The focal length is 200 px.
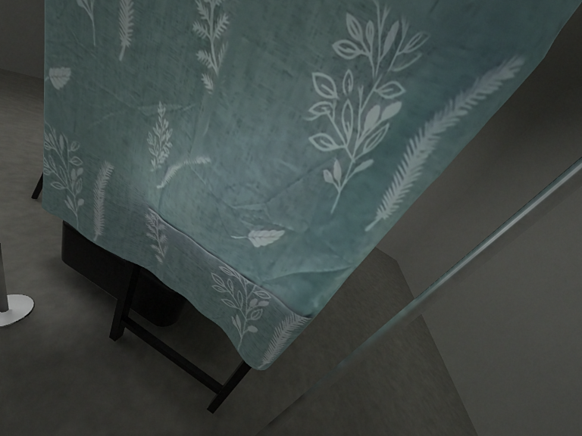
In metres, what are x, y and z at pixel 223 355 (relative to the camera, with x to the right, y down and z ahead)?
(-0.335, 0.680, 0.978)

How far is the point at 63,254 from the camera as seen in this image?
857 millimetres

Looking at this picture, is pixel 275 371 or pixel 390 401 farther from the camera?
pixel 390 401

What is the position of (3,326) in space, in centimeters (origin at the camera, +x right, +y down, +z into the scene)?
(-102.0, 38.6, 70.2)

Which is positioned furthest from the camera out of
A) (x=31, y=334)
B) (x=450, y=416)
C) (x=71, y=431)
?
(x=450, y=416)

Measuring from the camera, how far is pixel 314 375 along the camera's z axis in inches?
44.26

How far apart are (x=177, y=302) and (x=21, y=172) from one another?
4.728ft

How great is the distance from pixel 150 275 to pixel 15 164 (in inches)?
55.64

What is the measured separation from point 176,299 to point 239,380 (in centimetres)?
37.9

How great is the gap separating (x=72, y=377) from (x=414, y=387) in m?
1.911

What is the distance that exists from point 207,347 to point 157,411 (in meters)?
0.267

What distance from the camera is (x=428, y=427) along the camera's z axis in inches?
47.87

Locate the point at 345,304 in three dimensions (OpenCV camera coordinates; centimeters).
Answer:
(48.9, 78.3, 178.5)

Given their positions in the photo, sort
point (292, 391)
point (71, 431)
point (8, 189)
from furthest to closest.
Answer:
point (8, 189) > point (292, 391) > point (71, 431)

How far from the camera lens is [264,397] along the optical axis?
3.028ft

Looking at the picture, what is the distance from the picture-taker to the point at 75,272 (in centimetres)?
94.9

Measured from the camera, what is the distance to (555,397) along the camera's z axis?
1.157 metres

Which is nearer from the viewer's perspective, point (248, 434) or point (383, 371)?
point (248, 434)

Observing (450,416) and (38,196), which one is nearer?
(38,196)

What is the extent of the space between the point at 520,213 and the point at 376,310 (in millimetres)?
2026

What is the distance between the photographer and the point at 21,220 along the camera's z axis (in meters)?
1.016

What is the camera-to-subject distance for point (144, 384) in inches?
30.12

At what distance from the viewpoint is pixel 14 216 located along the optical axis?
1.013m
